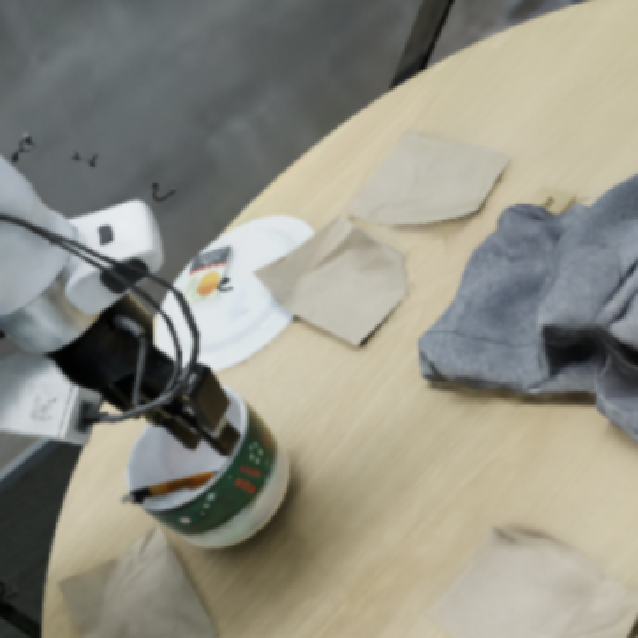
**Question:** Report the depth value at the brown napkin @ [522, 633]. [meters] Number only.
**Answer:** 1.21

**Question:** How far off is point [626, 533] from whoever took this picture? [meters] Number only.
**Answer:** 1.21

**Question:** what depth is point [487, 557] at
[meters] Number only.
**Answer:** 1.27

